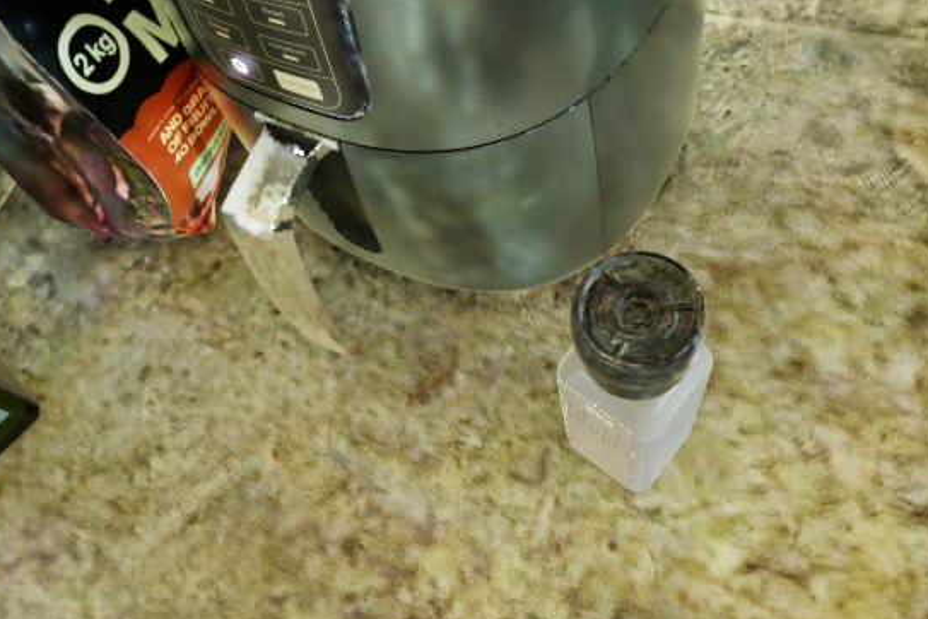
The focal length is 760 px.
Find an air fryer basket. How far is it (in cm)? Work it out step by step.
Position in the image: (527, 221)
Endpoints: (225, 198), (602, 242)
Span in the image = sqrt((602 - 225)^2 + (242 - 198)^2) = 380 px
Physical span ≈ 20.4 cm
Distance from the camera = focal length * physical span / span in the image = 760 * 20.4 / 380 = 40.8 cm
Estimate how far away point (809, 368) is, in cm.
44.1
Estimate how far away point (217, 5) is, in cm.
30.4
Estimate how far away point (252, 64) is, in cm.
32.6
